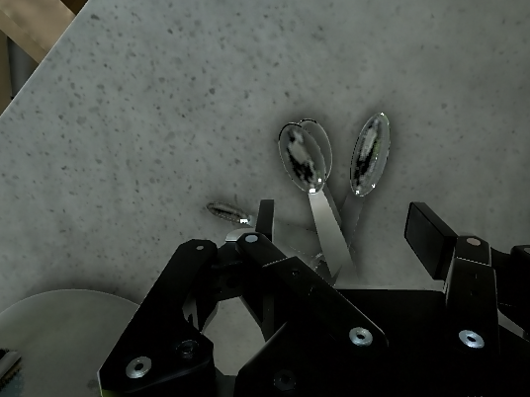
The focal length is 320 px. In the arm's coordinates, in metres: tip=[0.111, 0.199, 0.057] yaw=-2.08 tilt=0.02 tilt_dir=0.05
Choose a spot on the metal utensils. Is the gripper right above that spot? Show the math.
Metal utensils: at (369, 160)
Going straight down, the gripper lands at: (328, 187)
Offset right in the picture ≈ 0.023 m
Offset up in the picture ≈ 0.020 m
Picture right, in the arm's axes = (cos(yaw), sin(yaw)) = (cos(-2.08), sin(-2.08)) = (-0.487, -0.873)
Picture up, in the arm's axes = (-sin(yaw), cos(yaw)) = (0.873, -0.487)
Move = offset right * picture right + offset up * picture up = 0.023 * (-0.487, -0.873) + 0.020 * (0.873, -0.487) = (0.006, -0.030) m
Goal = tip + move = (0.111, 0.199) + (0.006, -0.030) = (0.117, 0.169) m
Distance to move = sqrt(0.006^2 + (-0.030)^2) = 0.031 m
Lined up (within 0.02 m)? 0.031 >= 0.02, so no
